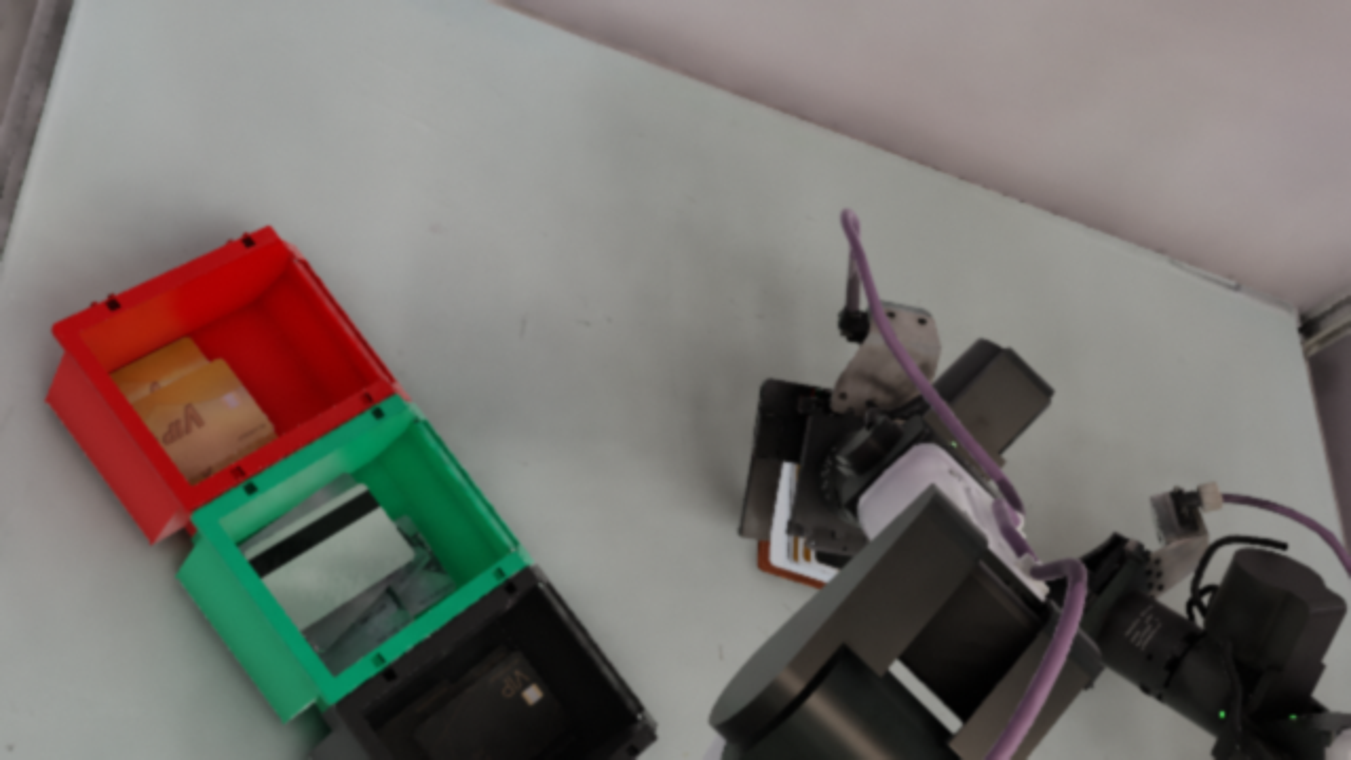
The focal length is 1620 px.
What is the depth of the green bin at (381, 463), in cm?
93.8
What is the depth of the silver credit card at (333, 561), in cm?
92.1
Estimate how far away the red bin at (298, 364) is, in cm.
92.6
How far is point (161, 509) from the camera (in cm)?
85.7
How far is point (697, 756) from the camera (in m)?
0.998
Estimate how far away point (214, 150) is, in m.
1.022
